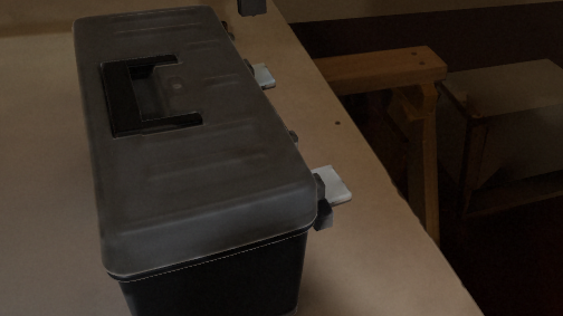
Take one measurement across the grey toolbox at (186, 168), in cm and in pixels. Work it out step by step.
Physical size ≈ 13.3 cm
Opposite edges: (91, 181), (301, 154)
Size in the image = √((301 − 91)² + (181 − 154)²) = 212 px
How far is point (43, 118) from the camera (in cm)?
63.6
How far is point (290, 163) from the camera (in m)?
0.386
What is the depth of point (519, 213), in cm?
174.7
